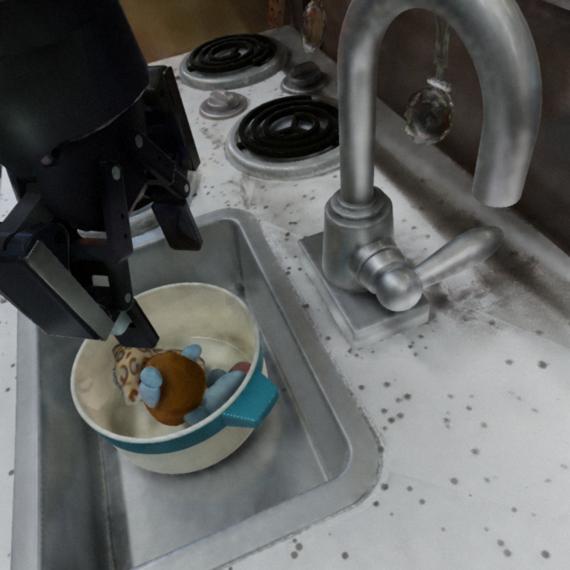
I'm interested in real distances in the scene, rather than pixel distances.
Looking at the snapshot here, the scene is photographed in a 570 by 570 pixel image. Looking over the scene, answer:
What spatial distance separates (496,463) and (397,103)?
1.162 feet

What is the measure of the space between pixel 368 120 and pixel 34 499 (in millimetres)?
255

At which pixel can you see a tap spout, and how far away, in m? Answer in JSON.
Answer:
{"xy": [507, 162], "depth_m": 0.168}

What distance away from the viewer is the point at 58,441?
29.1 cm

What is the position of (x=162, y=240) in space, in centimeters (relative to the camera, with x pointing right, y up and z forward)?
(-9.7, 3.5, 38.1)

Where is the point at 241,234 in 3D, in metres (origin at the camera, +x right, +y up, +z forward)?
(-0.034, 0.039, 0.375)

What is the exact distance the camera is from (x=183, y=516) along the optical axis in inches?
11.87

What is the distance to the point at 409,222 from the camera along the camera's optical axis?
1.182 feet

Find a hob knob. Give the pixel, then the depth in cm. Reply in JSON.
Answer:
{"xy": [217, 102], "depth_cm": 50.7}

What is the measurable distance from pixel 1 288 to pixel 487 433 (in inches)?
9.20

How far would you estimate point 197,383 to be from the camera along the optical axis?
305mm

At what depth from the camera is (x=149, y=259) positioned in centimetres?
38.7

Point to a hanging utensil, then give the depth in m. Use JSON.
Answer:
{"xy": [313, 27], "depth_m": 0.446}

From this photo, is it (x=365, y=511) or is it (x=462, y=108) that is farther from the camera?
(x=462, y=108)

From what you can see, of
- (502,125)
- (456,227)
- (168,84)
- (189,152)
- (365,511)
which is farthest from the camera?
(456,227)

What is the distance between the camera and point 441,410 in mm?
257

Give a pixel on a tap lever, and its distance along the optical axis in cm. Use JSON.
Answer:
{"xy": [382, 268], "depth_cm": 26.2}

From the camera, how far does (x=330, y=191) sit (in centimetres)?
39.7

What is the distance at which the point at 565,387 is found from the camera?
0.843 ft

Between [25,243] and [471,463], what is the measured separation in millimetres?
220

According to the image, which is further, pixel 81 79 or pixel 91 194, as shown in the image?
pixel 91 194
